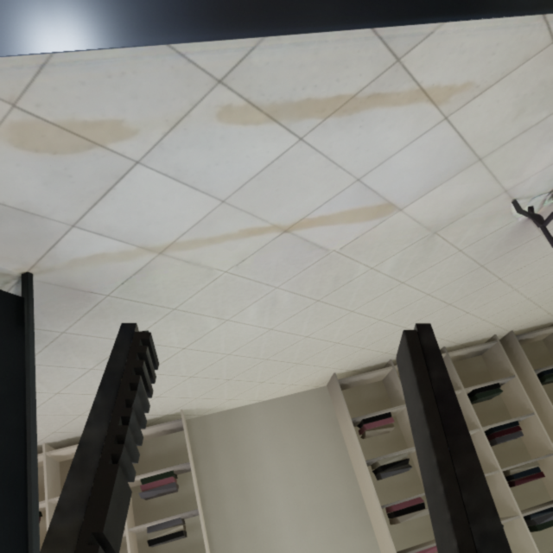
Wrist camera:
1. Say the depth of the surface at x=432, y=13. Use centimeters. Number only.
28.4
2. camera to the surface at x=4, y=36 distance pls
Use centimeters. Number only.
23.1
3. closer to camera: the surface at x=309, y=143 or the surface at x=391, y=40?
surface at x=391, y=40
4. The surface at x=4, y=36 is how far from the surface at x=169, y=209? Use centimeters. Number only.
184.0
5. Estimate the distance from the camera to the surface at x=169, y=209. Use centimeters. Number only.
203.7
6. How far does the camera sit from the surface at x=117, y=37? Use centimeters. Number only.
24.6
